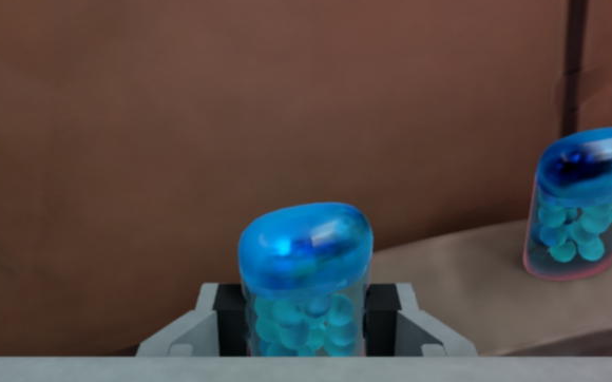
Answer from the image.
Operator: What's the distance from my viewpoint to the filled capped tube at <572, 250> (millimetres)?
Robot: About 229mm.
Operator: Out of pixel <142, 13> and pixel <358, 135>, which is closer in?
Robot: Pixel <142, 13>.
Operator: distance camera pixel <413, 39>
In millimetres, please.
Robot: About 215mm.
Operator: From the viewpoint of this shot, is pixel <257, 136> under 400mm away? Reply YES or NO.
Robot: YES.
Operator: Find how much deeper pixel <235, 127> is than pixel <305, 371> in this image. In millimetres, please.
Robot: About 91mm.
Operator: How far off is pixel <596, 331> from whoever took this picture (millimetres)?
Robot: About 238mm.
